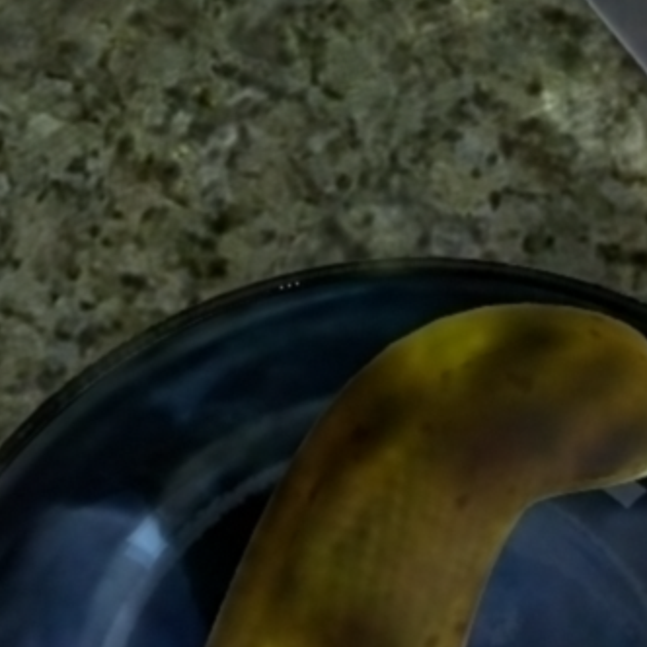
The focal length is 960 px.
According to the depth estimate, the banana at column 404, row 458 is 0.134 m from the camera.
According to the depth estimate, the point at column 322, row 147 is 0.250 m from the camera.
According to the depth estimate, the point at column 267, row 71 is 0.256 m from the camera.
